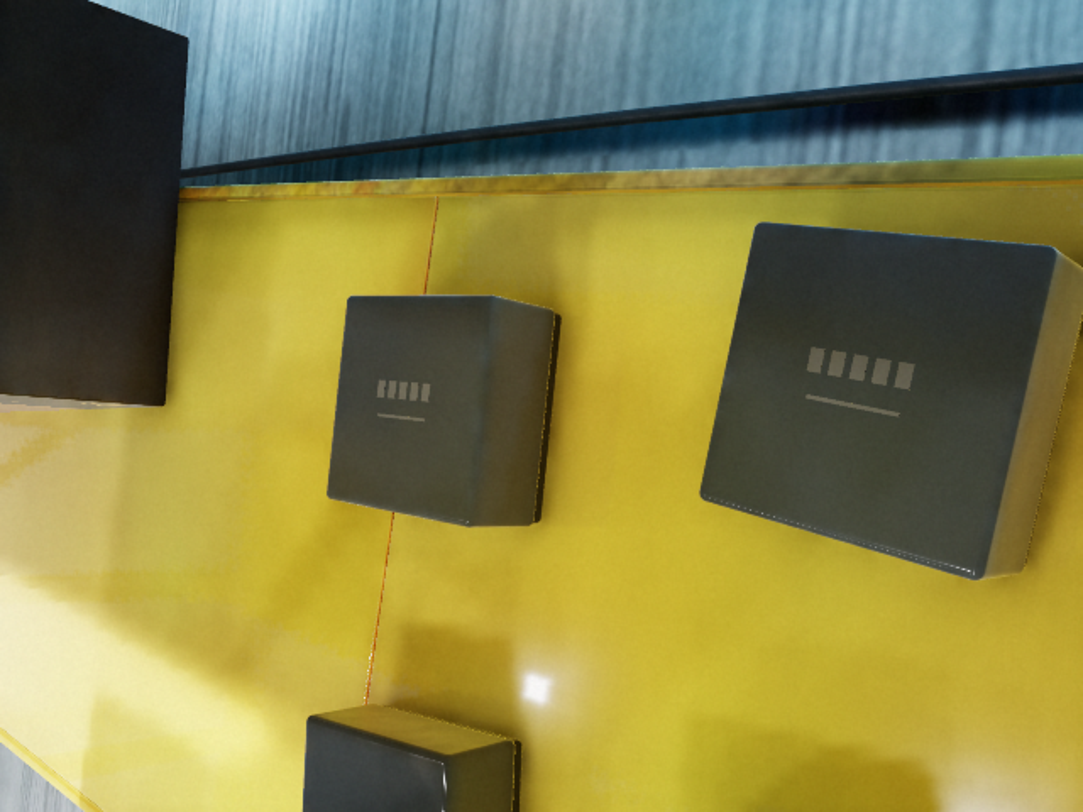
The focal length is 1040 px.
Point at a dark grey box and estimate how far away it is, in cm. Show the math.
Location: (456, 430)
Edge pixels: (432, 520), (456, 294)
Apparent size = √((456 - 432)² + (520 - 294)²) = 227 px
Actual size ≈ 11.2 cm
Depth = focal length × actual size / apparent size = 1040 × 11.2 / 227 = 51.3 cm
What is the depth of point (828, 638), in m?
0.432
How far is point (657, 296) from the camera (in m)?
0.501
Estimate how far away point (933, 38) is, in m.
0.649
